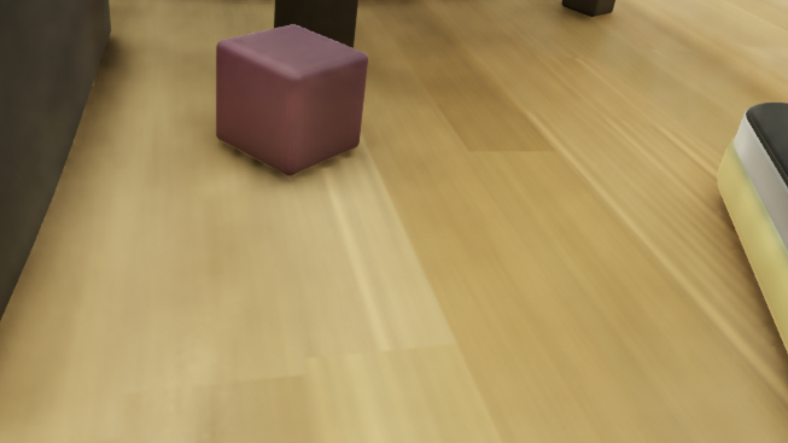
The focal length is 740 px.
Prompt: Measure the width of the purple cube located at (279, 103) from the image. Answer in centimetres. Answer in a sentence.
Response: The breadth of the purple cube located at (279, 103) is about 3.4 centimetres.

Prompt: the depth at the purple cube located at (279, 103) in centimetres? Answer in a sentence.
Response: Relative to the camera, the purple cube located at (279, 103) sits at a depth of 16.2 centimetres.

